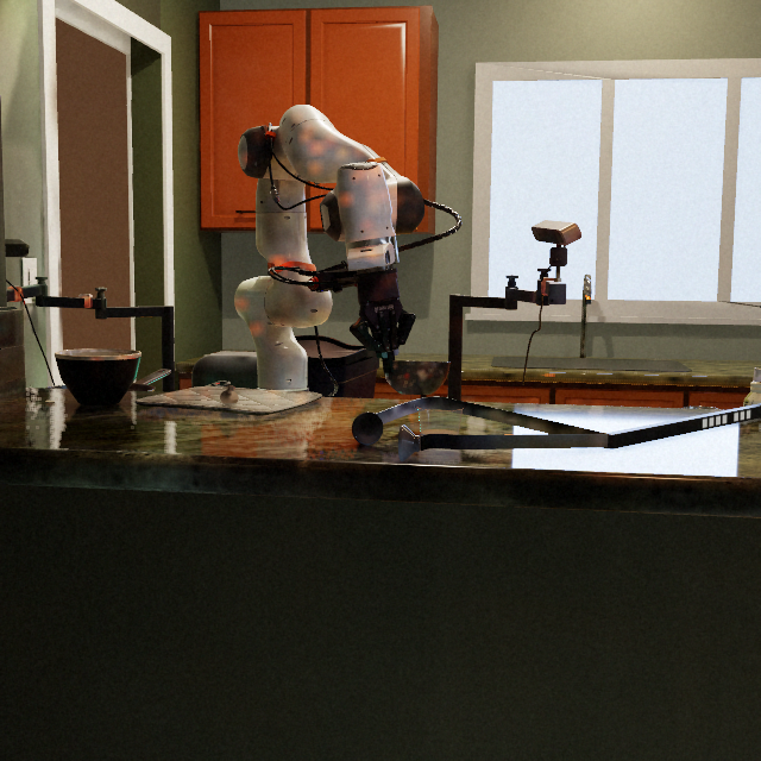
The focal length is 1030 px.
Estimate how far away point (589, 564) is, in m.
1.277
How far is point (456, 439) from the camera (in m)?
1.023
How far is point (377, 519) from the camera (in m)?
1.308
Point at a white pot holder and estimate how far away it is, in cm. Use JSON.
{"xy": [197, 398], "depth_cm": 135.4}
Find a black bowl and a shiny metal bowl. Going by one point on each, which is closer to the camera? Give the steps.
Black bowl: pixel (112, 378), depth ≈ 134.2 cm
Shiny metal bowl: pixel (425, 378), depth ≈ 175.5 cm
Compare the depths: 134.2 < 175.5
Closer to the camera: black bowl
